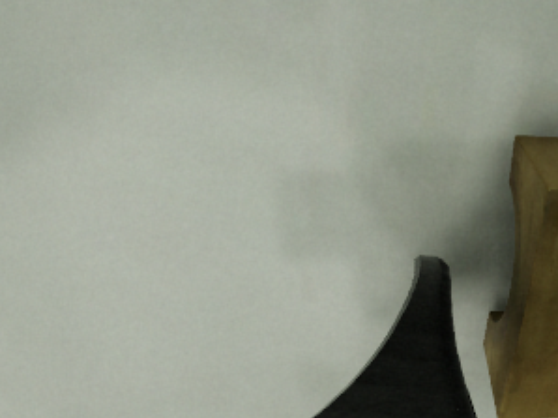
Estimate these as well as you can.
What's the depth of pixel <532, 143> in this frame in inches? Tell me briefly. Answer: Roughly 3.8 inches.
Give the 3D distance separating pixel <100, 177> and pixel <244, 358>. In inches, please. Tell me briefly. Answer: Estimated: 2.5 inches.
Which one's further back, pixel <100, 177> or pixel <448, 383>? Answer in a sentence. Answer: My answer is pixel <100, 177>.
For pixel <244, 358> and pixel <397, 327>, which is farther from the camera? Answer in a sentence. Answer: I think pixel <244, 358>.
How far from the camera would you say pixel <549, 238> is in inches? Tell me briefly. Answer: 3.2 inches.
